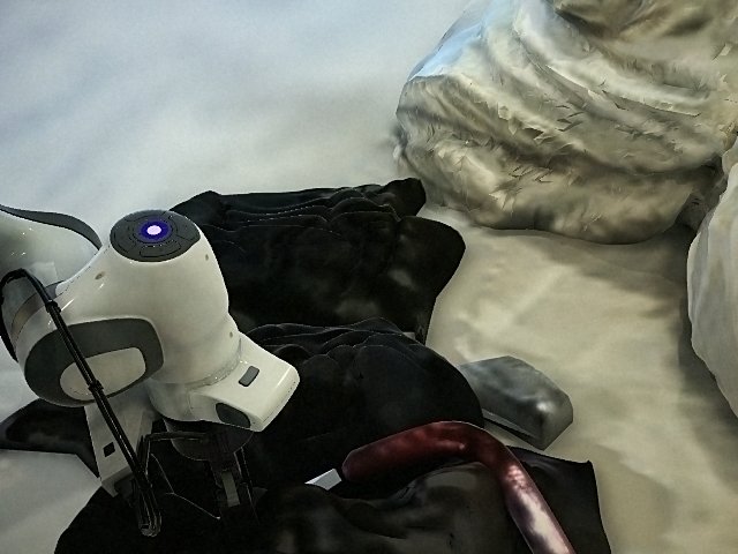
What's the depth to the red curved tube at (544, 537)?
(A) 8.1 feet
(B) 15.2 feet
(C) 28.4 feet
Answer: A
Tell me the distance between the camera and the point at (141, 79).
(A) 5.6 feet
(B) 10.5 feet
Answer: B
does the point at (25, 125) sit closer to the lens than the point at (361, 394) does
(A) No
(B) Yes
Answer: A
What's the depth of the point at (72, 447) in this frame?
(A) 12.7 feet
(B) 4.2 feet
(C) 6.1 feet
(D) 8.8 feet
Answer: D
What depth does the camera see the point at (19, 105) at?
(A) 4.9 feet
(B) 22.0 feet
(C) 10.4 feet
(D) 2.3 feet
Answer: C
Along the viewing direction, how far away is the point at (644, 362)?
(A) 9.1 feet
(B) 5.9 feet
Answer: A
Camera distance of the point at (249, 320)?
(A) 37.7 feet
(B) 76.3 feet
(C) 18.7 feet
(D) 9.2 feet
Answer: D
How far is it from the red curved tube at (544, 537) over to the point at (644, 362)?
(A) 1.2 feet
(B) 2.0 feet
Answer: A
